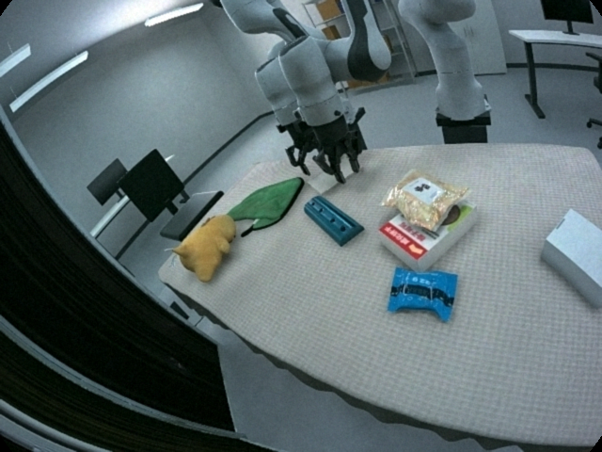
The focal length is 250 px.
Input: Work out how far the yellow plush toy near (x=194, y=253) is from the camera's viewpoint. A rough figure will do.
Output: Approximately 57 centimetres
Input: Depth order question: does the blue snack packet near (x=421, y=290) come after the teal long block near (x=323, y=207) going away from the camera? (Y/N)
Output: N
Input: ok so the surface at (x=565, y=218) and the green cloth near (x=268, y=206), which one is further away from the camera in this shot
Output: The green cloth near (x=268, y=206)
Input: how far away is the blue snack packet near (x=421, y=290) from the surface at (x=408, y=249)
A rough figure will do.
Output: Approximately 7 centimetres
Input: The surface at (x=290, y=156) or the surface at (x=408, y=249), farther from camera?
Output: The surface at (x=290, y=156)
Input: Please identify which of the surface at (x=426, y=205) and the surface at (x=280, y=217) is nearest the camera.
Output: The surface at (x=426, y=205)
Input: From the camera, how far is the surface at (x=423, y=275)? A rough figure will do.
Output: Approximately 34 centimetres
Input: camera to the surface at (x=340, y=140) distance pls
A rough figure will do.
Output: Approximately 54 centimetres
